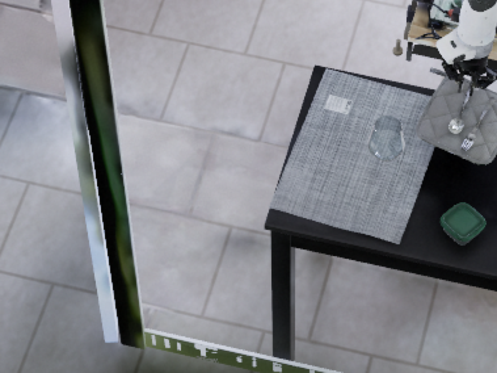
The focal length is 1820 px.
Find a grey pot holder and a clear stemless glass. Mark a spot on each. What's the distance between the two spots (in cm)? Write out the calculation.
Grey pot holder: pixel (432, 120), depth ≈ 440.1 cm
Clear stemless glass: pixel (392, 141), depth ≈ 438.4 cm
Offset in the image plane ≈ 10.8 cm
Depth offset = 440.1 - 438.4 = 1.7 cm
Total distance = √(offset in the image plane² + depth offset²) = √(10.8² + 1.7²) = 10.9 cm
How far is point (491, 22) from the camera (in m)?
4.113
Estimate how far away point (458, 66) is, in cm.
425.0
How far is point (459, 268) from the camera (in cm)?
429.6
